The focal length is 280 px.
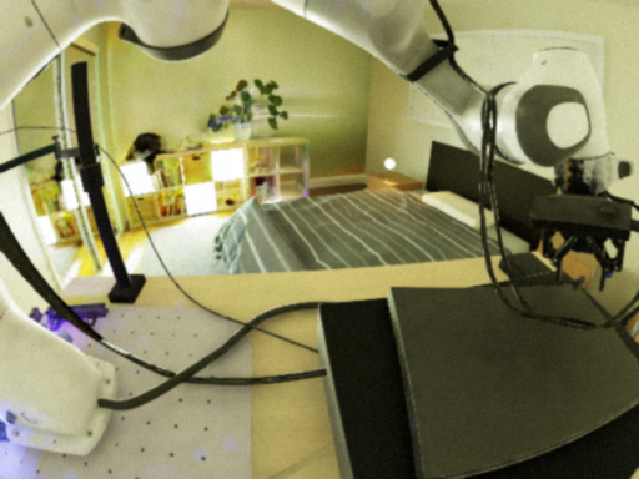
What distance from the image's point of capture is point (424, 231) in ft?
6.054

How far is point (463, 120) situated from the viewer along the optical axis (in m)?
0.305

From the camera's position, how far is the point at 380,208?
7.254 feet

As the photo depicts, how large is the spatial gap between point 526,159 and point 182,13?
349mm

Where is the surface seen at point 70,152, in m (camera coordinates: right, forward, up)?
(-0.644, 0.498, 0.224)

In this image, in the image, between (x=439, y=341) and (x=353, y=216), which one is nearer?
(x=439, y=341)

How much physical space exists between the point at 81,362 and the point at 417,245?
1.703m

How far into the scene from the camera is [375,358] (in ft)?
0.865

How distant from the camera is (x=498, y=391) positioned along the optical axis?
0.629 feet

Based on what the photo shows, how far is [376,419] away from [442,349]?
3.72 inches

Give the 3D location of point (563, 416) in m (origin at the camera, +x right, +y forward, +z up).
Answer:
(0.224, 0.150, -0.162)

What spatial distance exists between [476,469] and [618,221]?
27.5cm

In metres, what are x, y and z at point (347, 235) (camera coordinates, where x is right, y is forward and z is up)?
(0.179, 1.777, 0.028)

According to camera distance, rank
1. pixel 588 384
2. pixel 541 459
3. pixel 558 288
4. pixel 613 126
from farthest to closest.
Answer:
1. pixel 613 126
2. pixel 558 288
3. pixel 588 384
4. pixel 541 459

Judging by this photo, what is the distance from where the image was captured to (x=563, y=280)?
369mm

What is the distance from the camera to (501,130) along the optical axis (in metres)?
0.236

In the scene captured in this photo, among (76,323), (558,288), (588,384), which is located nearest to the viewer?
(588,384)

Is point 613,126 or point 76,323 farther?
point 613,126

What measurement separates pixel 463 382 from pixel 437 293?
130 mm

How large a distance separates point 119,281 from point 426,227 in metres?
1.859

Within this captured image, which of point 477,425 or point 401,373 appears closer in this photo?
point 477,425

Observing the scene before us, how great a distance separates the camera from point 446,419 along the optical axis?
176 mm

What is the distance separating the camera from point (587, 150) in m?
0.207
